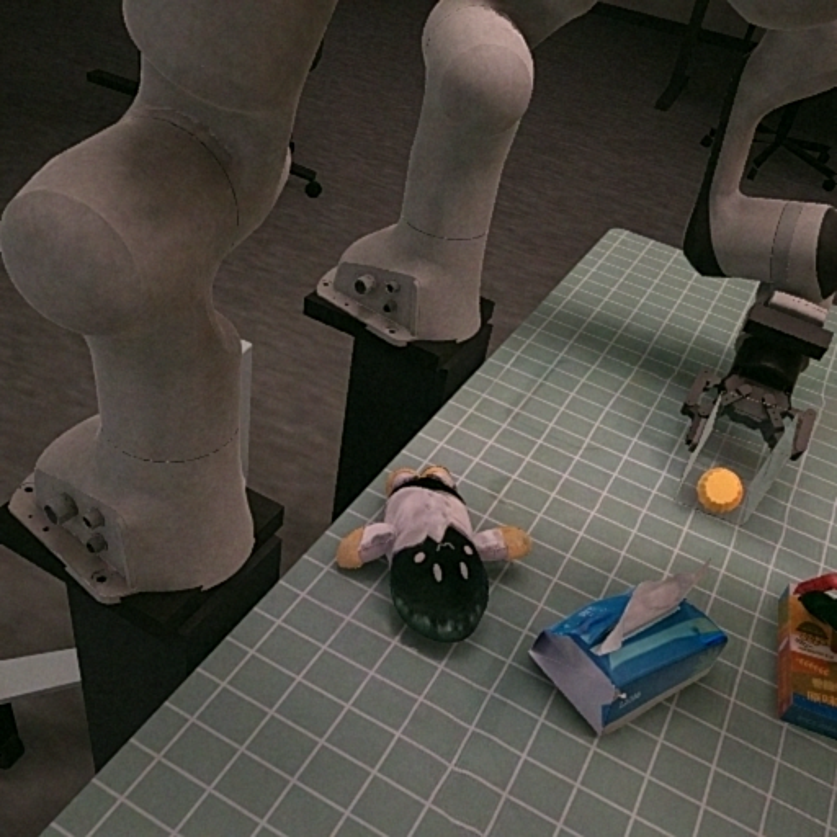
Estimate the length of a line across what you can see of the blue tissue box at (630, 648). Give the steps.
Actual size ≈ 14.1 cm
Opposite edges: (561, 691), (697, 607)
Apparent size = √((697 − 561)² + (691 − 607)²) = 160 px
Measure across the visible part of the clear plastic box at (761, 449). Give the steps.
Actual size ≈ 13.6 cm
Opposite edges: (734, 523), (777, 407)
Apparent size = √((777 − 734)² + (523 − 407)²) = 124 px
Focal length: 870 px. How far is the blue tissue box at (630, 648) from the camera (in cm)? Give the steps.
Distance = focal length × actual size ÷ apparent size = 870 × 14.1 ÷ 160 = 76.7 cm
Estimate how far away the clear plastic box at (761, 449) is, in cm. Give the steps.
Distance = focal length × actual size ÷ apparent size = 870 × 13.6 ÷ 124 = 95.4 cm
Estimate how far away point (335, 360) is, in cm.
232.1
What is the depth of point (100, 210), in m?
0.481
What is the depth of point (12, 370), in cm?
209.0
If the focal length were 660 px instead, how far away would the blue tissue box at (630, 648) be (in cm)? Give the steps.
Distance = focal length × actual size ÷ apparent size = 660 × 14.1 ÷ 160 = 58.2 cm
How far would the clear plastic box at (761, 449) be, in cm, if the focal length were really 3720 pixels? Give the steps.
Distance = focal length × actual size ÷ apparent size = 3720 × 13.6 ÷ 124 = 408.0 cm
